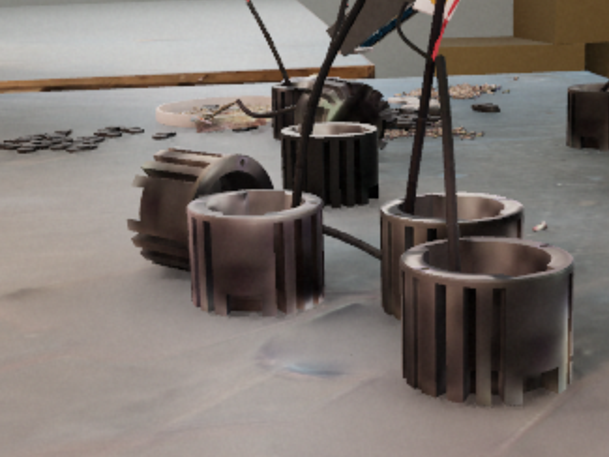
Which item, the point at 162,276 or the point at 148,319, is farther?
the point at 162,276

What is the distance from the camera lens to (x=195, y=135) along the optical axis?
0.846 meters

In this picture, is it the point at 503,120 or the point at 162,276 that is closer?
the point at 162,276

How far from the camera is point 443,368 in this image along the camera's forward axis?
1.107 feet

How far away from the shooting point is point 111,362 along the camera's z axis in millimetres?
375

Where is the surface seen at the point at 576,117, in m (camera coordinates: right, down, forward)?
(0.170, -0.070, 0.732)

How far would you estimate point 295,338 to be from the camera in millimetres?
394

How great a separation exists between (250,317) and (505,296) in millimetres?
121

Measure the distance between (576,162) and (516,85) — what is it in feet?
1.319

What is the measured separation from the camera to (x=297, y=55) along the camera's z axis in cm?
152.6

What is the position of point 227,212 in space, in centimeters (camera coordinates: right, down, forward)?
(-3.0, -0.6, 44.8)

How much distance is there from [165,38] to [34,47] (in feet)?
0.741

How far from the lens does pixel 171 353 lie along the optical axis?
15.07 inches

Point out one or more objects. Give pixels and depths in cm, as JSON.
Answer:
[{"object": "dark finned housing", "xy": [267, 257], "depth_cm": 41.1}]

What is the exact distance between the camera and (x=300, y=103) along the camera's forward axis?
28.21 inches

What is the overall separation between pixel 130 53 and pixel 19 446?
1.390 m

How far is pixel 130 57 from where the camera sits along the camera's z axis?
1.592 meters

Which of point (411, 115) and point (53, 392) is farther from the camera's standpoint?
point (411, 115)
